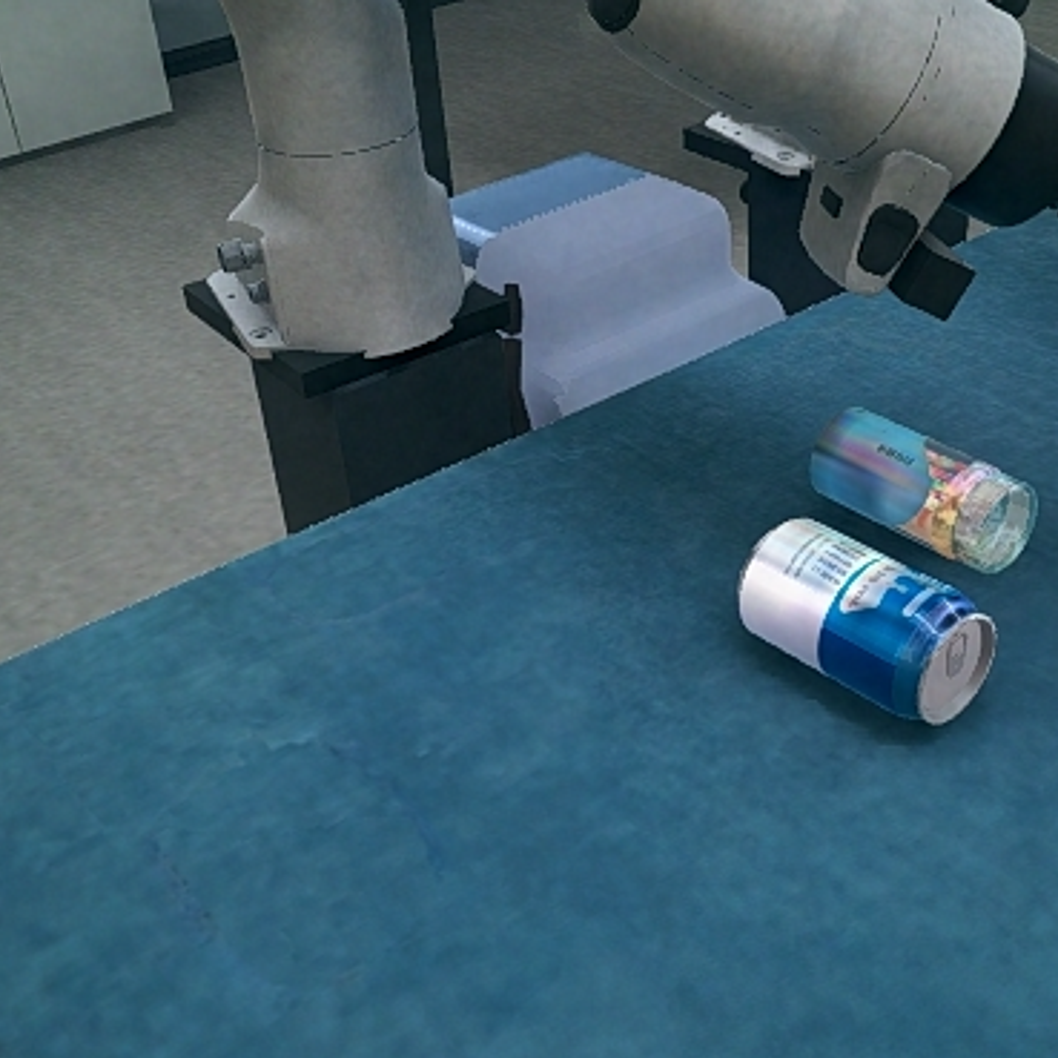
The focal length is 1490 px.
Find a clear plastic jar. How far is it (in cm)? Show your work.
Pixel: (884, 460)
Opposite edges: (876, 521), (920, 433)
Span in the image = sqrt((920 - 876)^2 + (521 - 433)^2) = 98 px
Real span ≈ 5.3 cm
Depth = focal length * real span / span in the image = 1490 * 5.3 / 98 = 80.6 cm
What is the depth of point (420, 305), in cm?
104.0
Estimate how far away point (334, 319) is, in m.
1.027
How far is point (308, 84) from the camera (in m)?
0.944
